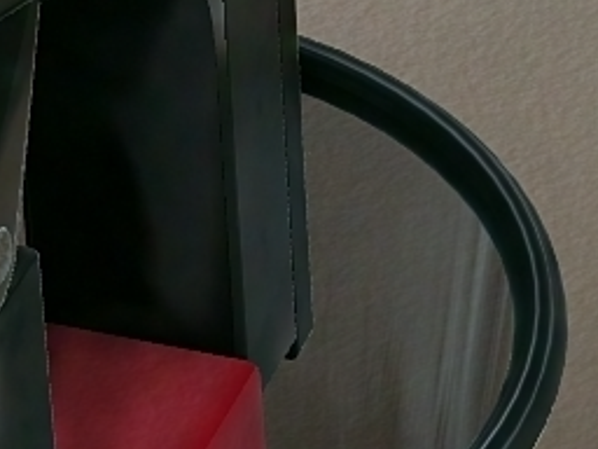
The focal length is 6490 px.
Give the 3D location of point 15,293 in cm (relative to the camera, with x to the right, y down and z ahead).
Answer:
(-2.2, 0.5, 49.2)

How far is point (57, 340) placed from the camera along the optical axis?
0.55m

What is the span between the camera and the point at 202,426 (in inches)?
21.13

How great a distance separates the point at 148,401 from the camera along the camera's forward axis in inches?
21.26

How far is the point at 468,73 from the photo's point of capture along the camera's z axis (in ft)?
2.36

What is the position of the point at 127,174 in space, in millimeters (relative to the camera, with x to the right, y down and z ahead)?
(-14, -4, 537)

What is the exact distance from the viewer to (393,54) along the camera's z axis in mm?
722

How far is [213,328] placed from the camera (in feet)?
1.79

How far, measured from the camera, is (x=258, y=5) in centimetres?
53.3

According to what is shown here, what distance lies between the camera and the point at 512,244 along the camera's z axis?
0.53m

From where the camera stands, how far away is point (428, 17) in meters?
0.73
